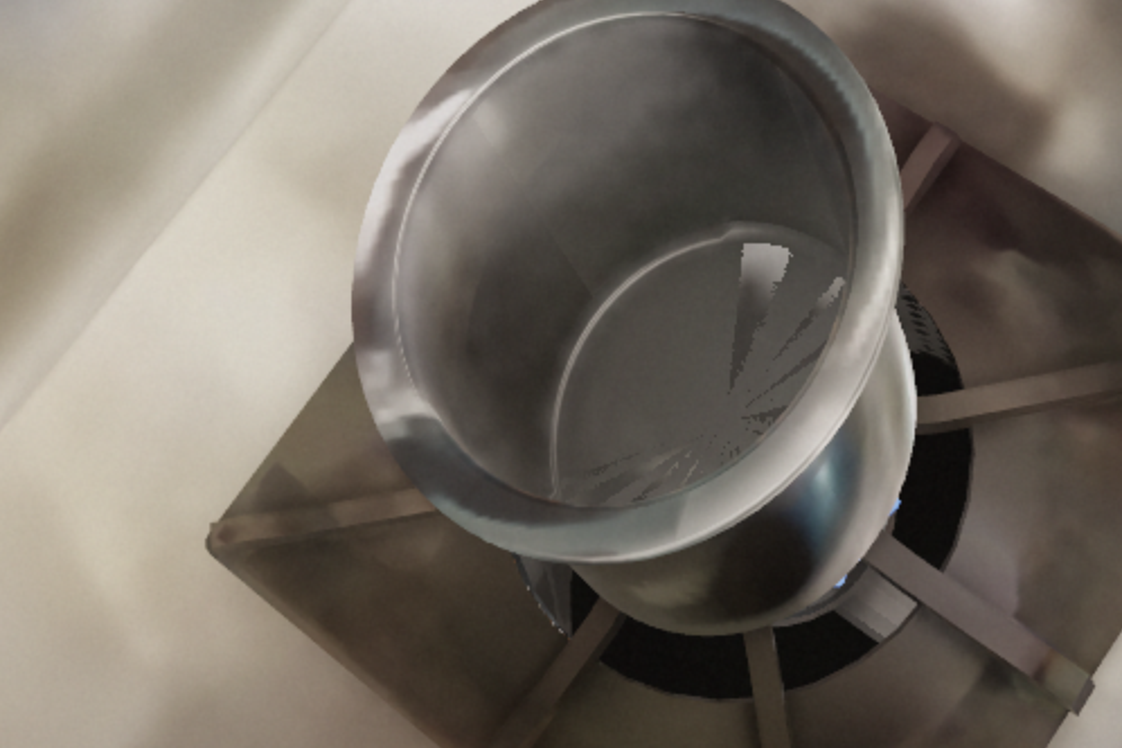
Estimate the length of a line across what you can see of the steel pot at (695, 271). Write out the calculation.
Physical size ≈ 20.1 cm
Edges: (351, 325), (898, 288)
Size in pixels = sqrt((898 - 351)^2 + (325 - 288)^2) = 548 px
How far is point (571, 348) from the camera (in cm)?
104.8
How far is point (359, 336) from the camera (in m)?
0.850
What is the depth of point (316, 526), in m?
1.060
